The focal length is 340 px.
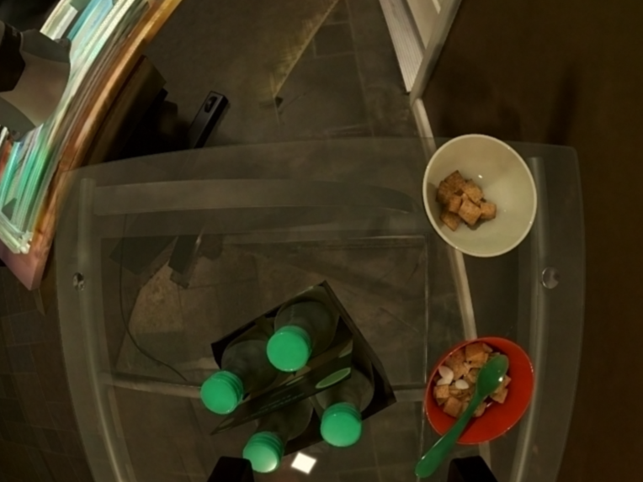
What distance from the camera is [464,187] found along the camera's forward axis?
33.0 centimetres

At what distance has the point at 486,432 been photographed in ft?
0.968

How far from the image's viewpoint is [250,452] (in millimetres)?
189

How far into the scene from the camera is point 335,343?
301 mm

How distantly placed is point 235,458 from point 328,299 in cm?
22.5

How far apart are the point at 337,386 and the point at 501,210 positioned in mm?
242

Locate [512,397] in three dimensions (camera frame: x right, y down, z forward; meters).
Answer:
(0.207, 0.173, 0.307)

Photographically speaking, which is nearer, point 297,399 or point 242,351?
point 297,399

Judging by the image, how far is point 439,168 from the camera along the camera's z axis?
32.5cm

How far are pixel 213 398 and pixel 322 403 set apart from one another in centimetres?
8.4

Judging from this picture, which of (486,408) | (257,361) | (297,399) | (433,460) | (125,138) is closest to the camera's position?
(297,399)

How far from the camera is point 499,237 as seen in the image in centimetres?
30.8

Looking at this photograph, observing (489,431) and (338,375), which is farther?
(489,431)

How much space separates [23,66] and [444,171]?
0.566 m

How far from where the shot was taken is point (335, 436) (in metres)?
0.184

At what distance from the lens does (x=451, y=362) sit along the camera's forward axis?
32.3 centimetres

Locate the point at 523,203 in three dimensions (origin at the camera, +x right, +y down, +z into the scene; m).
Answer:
(0.197, -0.037, 0.293)
